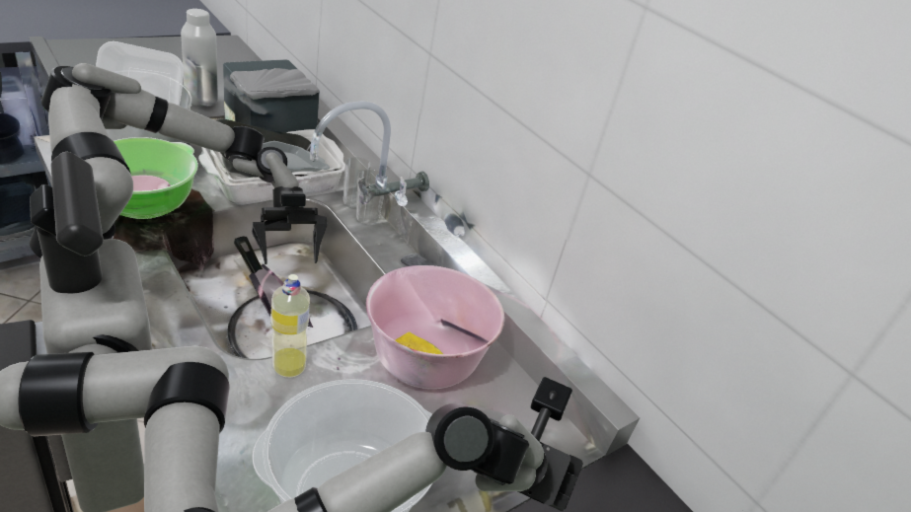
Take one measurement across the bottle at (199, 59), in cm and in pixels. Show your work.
True size ≈ 28.2 cm
Edge pixels: (196, 8), (202, 106)
Apparent size = √((202 − 196)² + (106 − 8)²) = 98 px
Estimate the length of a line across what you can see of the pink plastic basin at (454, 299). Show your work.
True size ≈ 26.6 cm
Edge pixels: (372, 327), (503, 327)
Apparent size = 503 − 372 = 131 px
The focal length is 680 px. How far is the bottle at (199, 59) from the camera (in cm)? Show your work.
Depth = focal length × true size ÷ apparent size = 680 × 28.2 ÷ 98 = 195.7 cm
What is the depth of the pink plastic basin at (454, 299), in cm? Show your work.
Depth = focal length × true size ÷ apparent size = 680 × 26.6 ÷ 131 = 138.1 cm
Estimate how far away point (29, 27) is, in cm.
225.5
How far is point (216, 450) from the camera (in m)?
0.77
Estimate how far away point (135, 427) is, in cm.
99.1
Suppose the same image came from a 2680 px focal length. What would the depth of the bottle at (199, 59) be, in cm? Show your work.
Depth = focal length × true size ÷ apparent size = 2680 × 28.2 ÷ 98 = 771.2 cm
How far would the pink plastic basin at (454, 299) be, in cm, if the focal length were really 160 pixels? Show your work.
Depth = focal length × true size ÷ apparent size = 160 × 26.6 ÷ 131 = 32.5 cm
